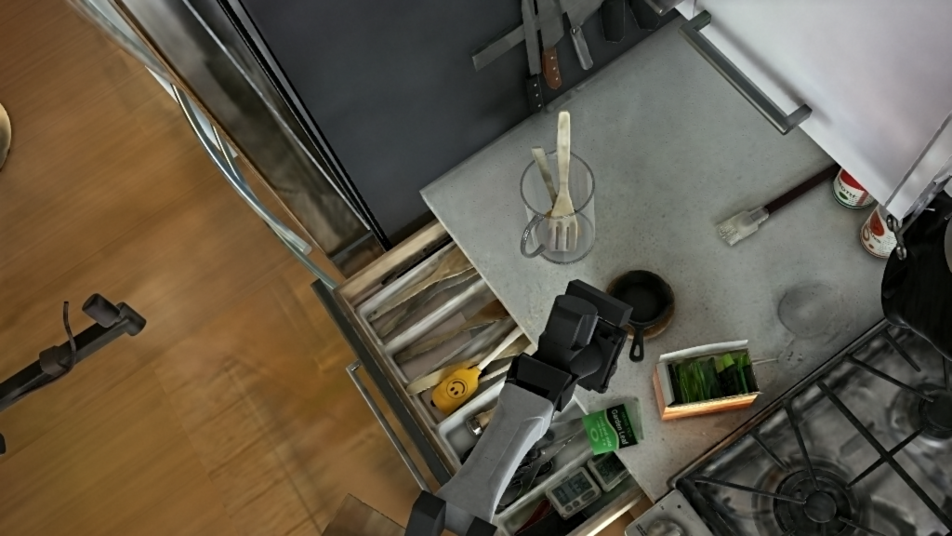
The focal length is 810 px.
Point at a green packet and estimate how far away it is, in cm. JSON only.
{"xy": [614, 433], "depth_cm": 127.9}
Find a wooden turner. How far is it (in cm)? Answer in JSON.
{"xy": [455, 268], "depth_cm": 155.5}
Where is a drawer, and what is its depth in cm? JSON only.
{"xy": [443, 467], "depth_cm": 135.3}
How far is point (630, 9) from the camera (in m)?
1.41
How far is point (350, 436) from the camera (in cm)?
227.5
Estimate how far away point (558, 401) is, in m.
1.01
